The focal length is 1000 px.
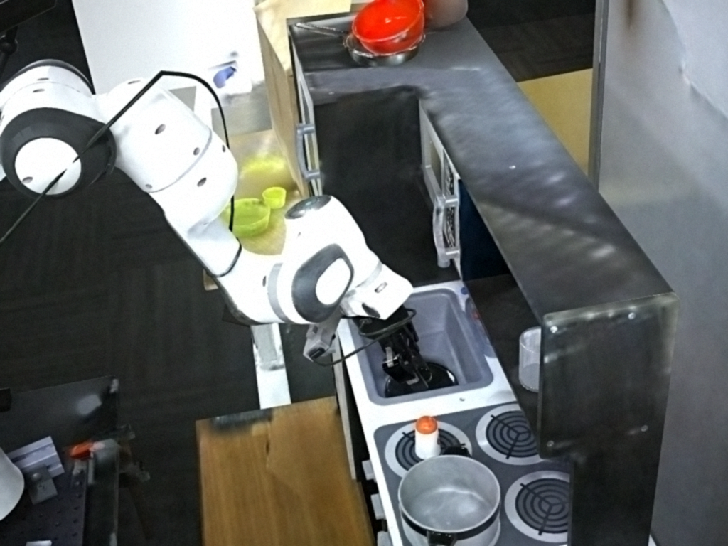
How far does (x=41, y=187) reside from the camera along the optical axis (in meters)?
1.08

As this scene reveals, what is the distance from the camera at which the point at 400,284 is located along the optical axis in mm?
1391

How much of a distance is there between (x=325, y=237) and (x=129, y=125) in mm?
326

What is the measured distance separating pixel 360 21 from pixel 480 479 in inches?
28.72

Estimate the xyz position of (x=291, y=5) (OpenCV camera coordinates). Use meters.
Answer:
(-0.165, -0.613, 2.292)

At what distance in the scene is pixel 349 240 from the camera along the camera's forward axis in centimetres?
137.3

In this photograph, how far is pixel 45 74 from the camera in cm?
114.8

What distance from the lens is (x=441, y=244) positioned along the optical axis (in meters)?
1.30

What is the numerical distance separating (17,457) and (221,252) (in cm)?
48.8

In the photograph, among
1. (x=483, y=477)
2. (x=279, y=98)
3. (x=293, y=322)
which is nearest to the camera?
(x=483, y=477)

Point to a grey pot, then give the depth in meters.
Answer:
[431,506], 1.277 meters

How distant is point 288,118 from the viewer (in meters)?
2.19

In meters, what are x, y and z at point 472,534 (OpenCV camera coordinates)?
(0.127, 0.307, 1.177)

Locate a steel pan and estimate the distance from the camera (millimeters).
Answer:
(349, 41), 1554 millimeters

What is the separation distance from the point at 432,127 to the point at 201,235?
35.0 cm

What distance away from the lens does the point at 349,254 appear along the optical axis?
1.38m

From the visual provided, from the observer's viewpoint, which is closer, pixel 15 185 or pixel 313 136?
pixel 15 185

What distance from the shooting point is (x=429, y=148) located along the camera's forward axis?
1488 mm

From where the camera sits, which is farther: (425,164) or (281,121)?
(281,121)
